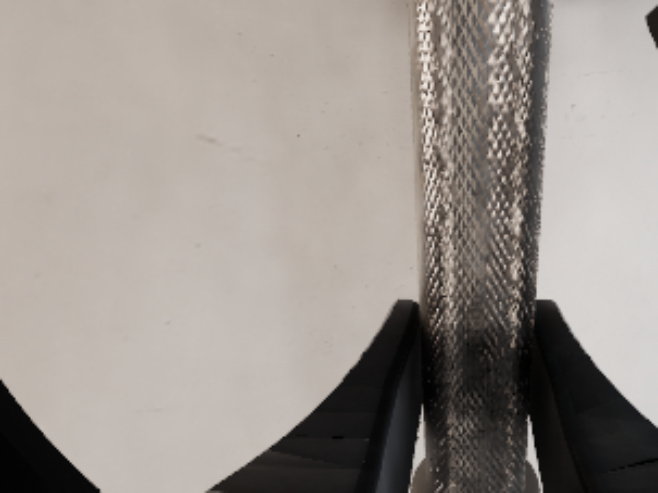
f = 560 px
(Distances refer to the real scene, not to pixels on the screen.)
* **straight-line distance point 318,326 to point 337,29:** 15 cm
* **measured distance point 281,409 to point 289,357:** 3 cm
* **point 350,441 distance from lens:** 9 cm
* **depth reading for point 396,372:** 11 cm
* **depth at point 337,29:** 27 cm
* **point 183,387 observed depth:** 30 cm
